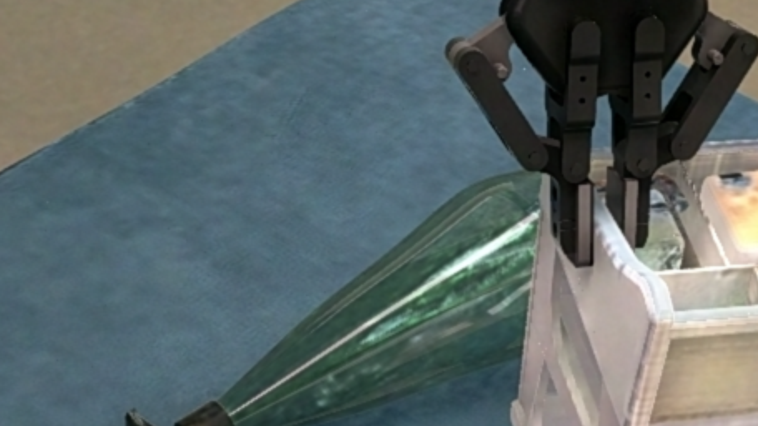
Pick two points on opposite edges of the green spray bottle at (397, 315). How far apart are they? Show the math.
Real span ≈ 7.5 cm
Edges: (362, 272), (451, 381)
Apparent span = √((451 − 362)² + (381 − 272)²) = 141 px
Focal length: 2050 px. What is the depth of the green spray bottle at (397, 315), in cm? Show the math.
Depth = focal length × real span ÷ apparent span = 2050 × 7.5 ÷ 141 = 109.0 cm
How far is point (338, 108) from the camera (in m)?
1.322
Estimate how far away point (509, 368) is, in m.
1.140
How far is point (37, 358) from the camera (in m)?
1.120
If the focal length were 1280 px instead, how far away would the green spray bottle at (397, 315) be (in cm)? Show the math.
Depth = focal length × real span ÷ apparent span = 1280 × 7.5 ÷ 141 = 68.1 cm
